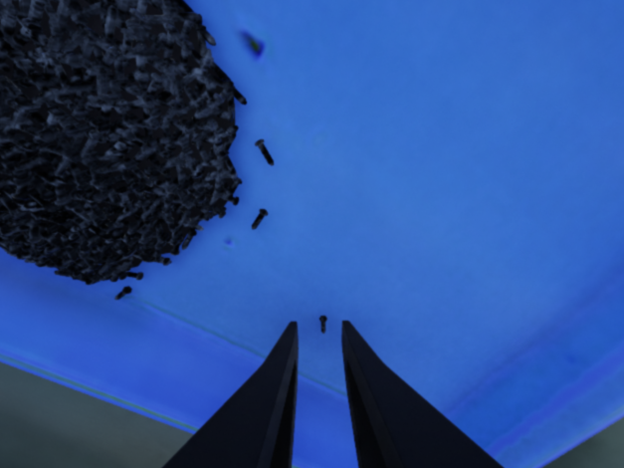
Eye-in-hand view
Work out whether the spot at pixel (337, 281) or the spot at pixel (153, 3) is the more distant one.
The more distant is the spot at pixel (337, 281).
Work out whether the spot at pixel (271, 321) or the spot at pixel (322, 111) is the more distant one.
The more distant is the spot at pixel (271, 321).
Work out whether the spot at pixel (399, 216) or the spot at pixel (330, 370) is the more distant one.
The more distant is the spot at pixel (330, 370).
